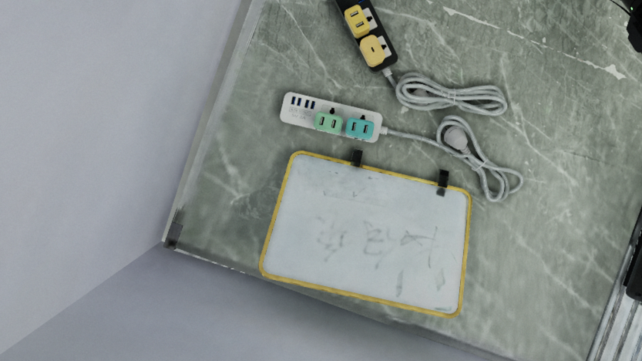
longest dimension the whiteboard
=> 0.297 metres
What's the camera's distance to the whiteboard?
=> 0.952 metres
